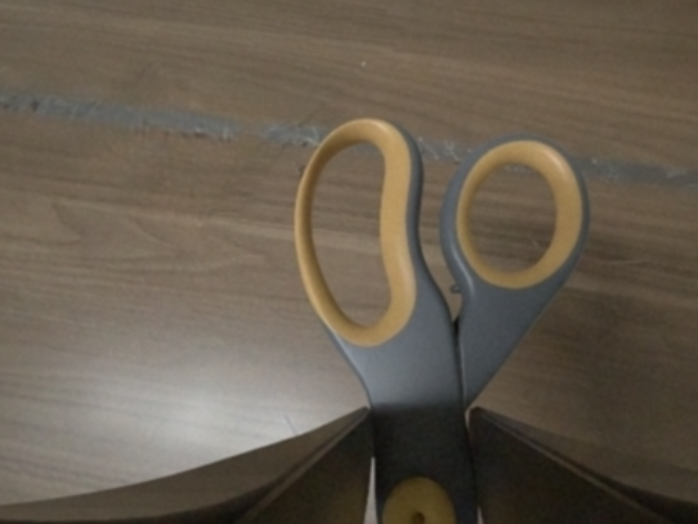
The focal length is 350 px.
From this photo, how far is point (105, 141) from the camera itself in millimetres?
304

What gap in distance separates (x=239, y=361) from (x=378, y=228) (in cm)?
11.7

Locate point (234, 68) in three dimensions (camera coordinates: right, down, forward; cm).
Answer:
(-8.8, -15.9, 30.7)

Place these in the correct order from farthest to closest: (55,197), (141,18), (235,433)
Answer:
(141,18)
(55,197)
(235,433)

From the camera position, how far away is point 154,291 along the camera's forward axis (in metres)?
0.256

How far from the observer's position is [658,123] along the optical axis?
0.723ft

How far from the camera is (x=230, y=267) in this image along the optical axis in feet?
0.823

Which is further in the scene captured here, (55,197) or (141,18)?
(141,18)

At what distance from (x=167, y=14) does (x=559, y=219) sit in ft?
1.271

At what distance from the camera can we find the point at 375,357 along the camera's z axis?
9.1 centimetres

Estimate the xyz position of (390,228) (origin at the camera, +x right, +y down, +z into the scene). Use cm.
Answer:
(1.3, -1.0, 9.9)

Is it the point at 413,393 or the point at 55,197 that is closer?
the point at 413,393

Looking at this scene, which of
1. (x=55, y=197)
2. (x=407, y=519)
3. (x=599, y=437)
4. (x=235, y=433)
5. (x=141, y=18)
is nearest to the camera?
(x=407, y=519)

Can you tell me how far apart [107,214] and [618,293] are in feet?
1.137

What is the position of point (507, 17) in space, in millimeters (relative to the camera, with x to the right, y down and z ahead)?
(138, -209, 274)

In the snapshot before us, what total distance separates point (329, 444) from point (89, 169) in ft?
1.050

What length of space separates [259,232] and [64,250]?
0.132 m

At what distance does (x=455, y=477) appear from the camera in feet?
0.265

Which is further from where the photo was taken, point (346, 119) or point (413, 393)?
point (346, 119)

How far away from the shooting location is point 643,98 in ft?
0.749

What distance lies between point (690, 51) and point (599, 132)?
0.115 m

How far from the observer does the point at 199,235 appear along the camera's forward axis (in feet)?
0.862

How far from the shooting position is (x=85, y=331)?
0.256 meters
